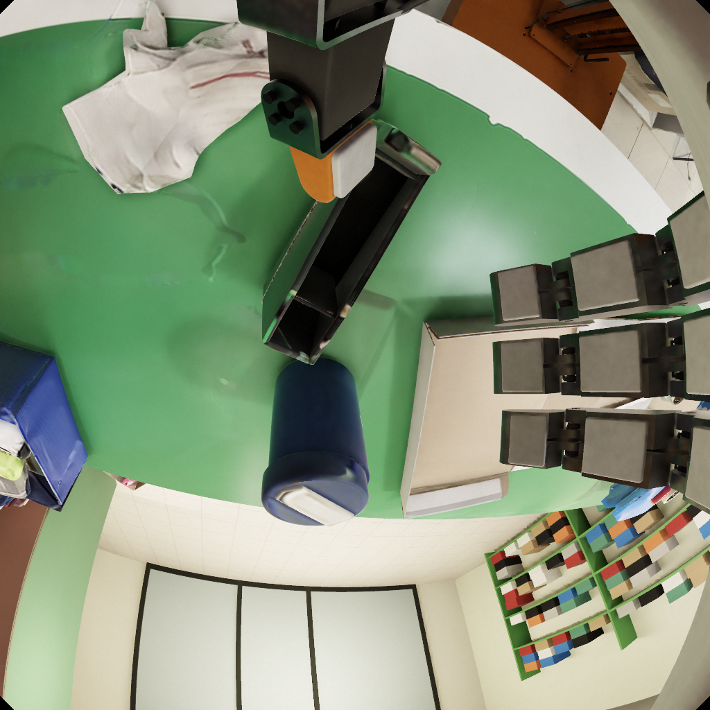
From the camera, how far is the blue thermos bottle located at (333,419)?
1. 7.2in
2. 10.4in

2. 10.4in

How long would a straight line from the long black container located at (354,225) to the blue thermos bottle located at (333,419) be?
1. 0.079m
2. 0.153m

2. 0.153m

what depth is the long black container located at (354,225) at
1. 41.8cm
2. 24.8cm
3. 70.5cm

2. 24.8cm

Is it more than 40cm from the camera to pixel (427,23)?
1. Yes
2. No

2. No

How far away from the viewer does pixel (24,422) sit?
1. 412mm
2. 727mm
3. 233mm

3. 233mm

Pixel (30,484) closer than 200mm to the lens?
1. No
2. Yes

1. No

